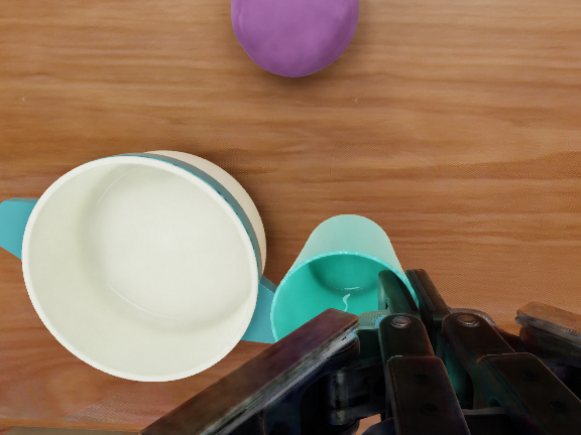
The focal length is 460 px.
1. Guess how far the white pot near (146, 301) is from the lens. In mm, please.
Looks like 308 millimeters.
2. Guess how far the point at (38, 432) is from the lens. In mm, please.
Looks like 387 millimeters.
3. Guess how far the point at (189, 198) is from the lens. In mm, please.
Looks like 287 millimeters.
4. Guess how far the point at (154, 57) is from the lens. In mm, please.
Looks like 270 millimeters.
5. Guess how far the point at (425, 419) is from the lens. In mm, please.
Looks like 79 millimeters.
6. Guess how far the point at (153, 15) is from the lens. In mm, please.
Looks like 264 millimeters.
